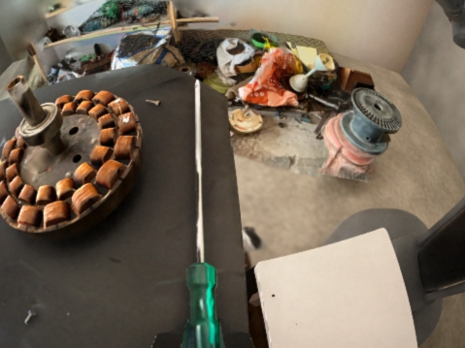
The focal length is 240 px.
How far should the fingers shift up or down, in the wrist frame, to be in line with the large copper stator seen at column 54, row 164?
up 102 mm
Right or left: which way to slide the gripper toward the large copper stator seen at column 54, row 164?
left
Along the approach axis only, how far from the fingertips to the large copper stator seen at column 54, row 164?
21 mm
